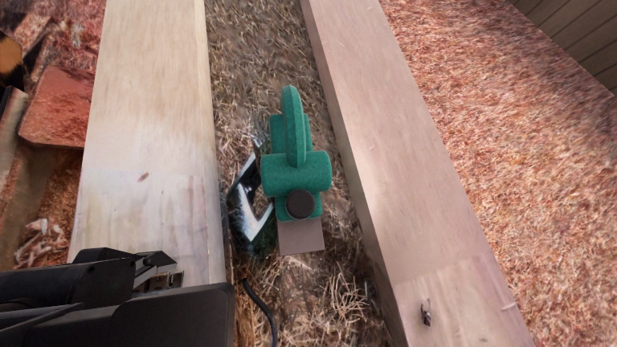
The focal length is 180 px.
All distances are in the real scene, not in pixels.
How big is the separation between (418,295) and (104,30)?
2.389 ft

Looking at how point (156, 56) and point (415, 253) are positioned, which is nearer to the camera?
point (415, 253)

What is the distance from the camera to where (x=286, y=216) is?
0.286 metres

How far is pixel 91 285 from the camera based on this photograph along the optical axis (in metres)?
0.120

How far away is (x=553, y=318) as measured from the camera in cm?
106.7

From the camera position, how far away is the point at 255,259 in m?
0.313

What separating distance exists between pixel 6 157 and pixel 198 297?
1.644 m

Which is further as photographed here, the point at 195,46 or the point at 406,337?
the point at 195,46

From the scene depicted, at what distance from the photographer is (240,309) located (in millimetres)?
289

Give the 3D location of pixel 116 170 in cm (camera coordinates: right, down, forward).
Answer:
(-29.2, -0.4, 27.7)

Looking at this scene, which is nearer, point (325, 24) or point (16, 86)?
point (325, 24)

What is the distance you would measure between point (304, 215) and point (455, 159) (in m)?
1.567

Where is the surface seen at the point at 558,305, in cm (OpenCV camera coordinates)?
(149.9, 79.1, 109.5)

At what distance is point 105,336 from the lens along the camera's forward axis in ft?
0.246

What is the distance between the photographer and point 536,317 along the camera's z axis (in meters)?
1.059

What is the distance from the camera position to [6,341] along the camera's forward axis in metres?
0.066

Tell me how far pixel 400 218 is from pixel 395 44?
0.406m
